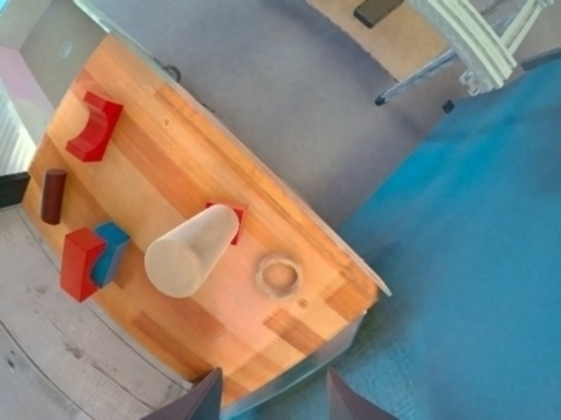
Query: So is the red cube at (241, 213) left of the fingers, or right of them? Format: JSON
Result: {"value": "left"}
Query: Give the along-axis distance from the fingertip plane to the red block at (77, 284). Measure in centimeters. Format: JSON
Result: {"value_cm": 5.5}
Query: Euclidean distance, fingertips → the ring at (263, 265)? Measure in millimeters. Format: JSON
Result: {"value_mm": 105}
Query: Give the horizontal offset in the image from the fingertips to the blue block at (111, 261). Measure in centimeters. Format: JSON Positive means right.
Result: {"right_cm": -15.6}
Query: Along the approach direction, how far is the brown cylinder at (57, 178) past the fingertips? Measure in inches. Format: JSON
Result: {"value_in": 2.5}
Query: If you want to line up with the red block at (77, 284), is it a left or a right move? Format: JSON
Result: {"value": "left"}
